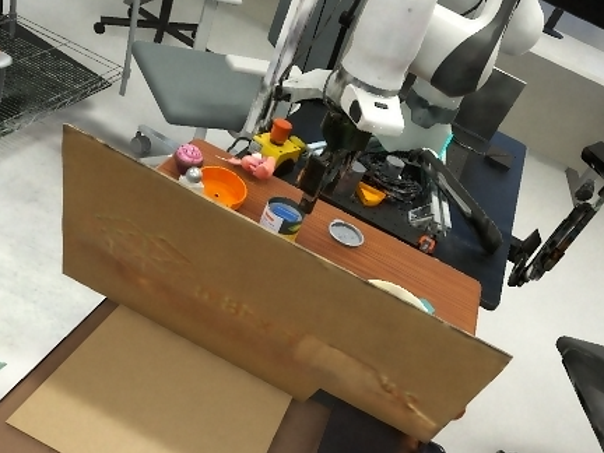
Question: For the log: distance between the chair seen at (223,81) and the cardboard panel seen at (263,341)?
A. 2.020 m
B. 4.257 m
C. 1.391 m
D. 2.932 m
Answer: C

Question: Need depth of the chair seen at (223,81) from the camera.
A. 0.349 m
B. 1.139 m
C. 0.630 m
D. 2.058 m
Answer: D

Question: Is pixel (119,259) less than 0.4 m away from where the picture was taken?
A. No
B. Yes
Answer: A

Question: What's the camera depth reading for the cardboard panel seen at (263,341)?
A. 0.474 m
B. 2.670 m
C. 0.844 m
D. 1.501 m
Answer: C

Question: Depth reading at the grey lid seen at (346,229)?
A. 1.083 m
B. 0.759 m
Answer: A

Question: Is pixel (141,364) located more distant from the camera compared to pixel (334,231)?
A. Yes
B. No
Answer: B

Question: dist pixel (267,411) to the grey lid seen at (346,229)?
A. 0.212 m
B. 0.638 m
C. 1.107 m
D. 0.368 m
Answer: D

